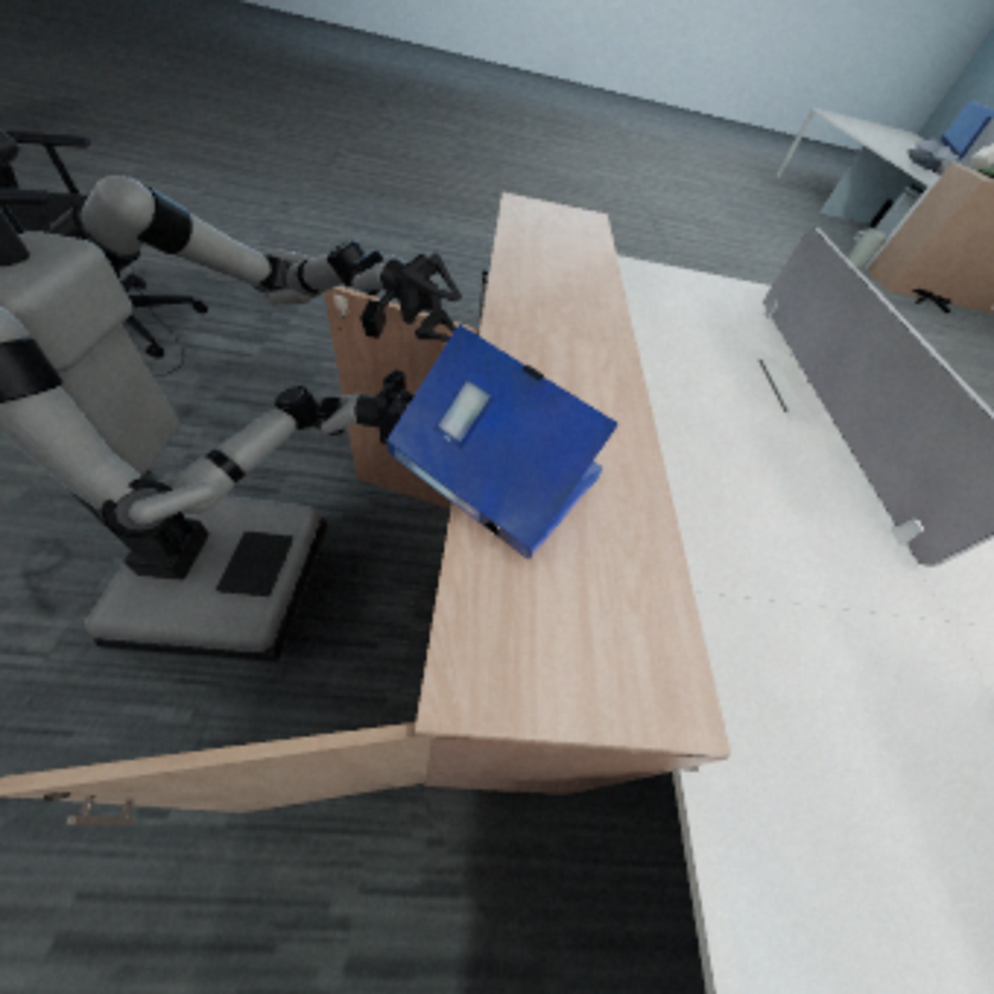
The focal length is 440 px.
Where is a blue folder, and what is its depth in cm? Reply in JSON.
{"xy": [542, 437], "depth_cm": 68.0}
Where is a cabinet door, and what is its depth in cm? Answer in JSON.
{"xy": [176, 767], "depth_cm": 49.2}
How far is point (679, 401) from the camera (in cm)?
126.9
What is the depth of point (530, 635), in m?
0.63
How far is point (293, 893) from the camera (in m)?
1.04
